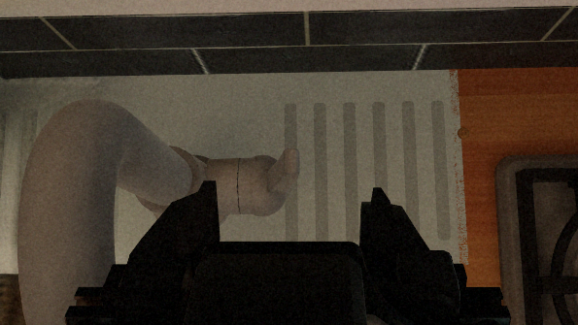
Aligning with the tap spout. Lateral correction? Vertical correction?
6.6 centimeters to the left, 1.4 centimeters up
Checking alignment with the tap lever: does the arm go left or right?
Left
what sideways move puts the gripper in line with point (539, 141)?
14.6 centimeters to the right
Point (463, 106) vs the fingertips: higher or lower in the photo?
Higher
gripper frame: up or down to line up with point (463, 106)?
Down
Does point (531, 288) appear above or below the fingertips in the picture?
Below
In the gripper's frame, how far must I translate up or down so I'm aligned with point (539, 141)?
8.1 centimeters down
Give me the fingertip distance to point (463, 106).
25.2 centimeters
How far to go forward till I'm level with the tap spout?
0.9 centimeters
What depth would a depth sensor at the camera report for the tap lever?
35.3 centimeters
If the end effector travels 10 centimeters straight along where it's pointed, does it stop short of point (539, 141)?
Yep
